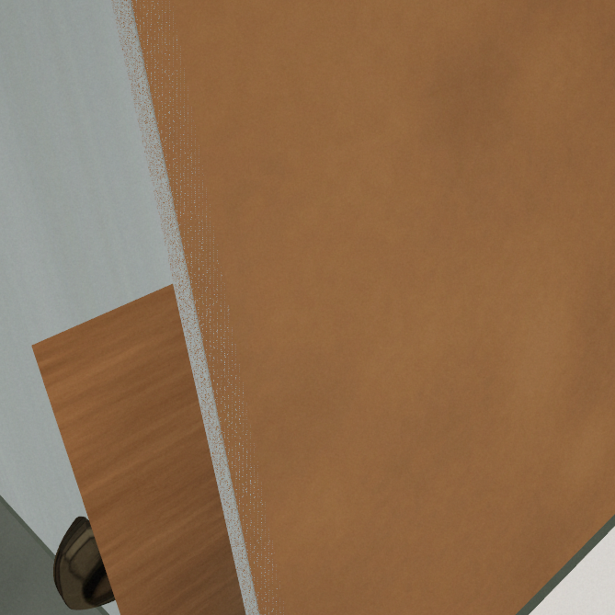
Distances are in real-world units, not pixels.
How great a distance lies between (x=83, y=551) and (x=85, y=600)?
0.449ft

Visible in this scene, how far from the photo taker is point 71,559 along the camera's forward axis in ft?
7.69

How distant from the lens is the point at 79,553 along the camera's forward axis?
2328 mm

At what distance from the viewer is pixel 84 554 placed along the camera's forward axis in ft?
7.59

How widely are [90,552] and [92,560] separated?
0.03 metres

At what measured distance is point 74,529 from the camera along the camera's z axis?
2420 mm

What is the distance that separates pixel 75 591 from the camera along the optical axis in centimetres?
230.0

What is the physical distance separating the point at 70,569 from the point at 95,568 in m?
0.11

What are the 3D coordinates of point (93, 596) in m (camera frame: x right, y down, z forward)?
(-0.605, 0.816, 2.271)

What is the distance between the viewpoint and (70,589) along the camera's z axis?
231.6 centimetres

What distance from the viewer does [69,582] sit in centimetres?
232.2

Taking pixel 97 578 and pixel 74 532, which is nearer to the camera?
pixel 97 578

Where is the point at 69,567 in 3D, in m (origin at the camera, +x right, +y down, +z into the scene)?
(-0.691, 0.756, 2.338)

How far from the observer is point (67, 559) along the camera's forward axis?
2.36 m

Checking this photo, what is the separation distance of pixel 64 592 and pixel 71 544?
0.440 ft

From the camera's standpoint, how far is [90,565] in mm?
2281

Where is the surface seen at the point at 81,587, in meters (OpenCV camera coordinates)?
(-0.642, 0.797, 2.286)

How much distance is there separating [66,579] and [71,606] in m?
0.08

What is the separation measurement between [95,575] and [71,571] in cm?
10.5
